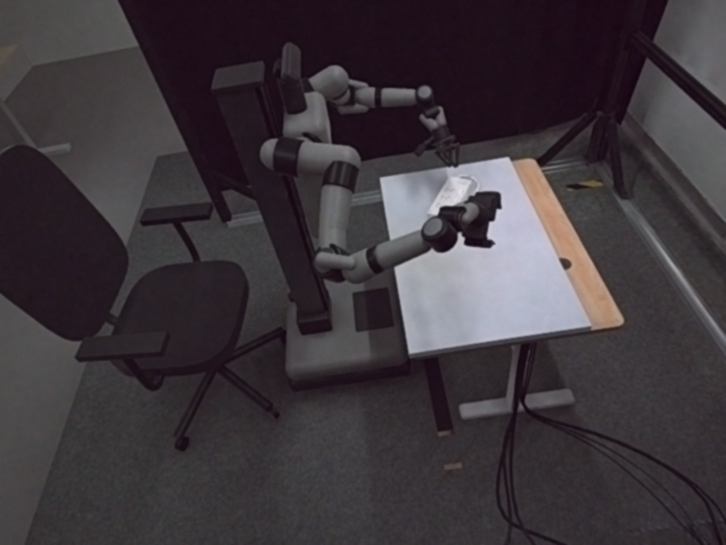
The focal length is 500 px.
Operator: Can you tell how far the office chair at x=39, y=250 is from the camera?
Robot: 148 centimetres.
Operator: How much distance separates the camera from the spot at pixel x=37, y=289?
Robot: 145 centimetres.
Operator: Verify: the spot at pixel x=383, y=158 has smaller depth from the camera than the spot at pixel x=89, y=263. Answer yes or no.
Robot: No.
Operator: how far away is the spot at pixel x=451, y=60 from the camera in this shot
Robot: 263 centimetres.
Operator: Taking 500 centimetres as the threshold, is the spot at pixel x=475, y=13 beyond it from the camera? Answer yes or no.
Robot: No.
Operator: How far is the office chair at x=39, y=250 from the spot at pixel x=350, y=287?
Robot: 111 centimetres.
Operator: Find the distance between the spot at pixel x=475, y=13 and the spot at pixel x=383, y=158.
Robot: 93 centimetres.
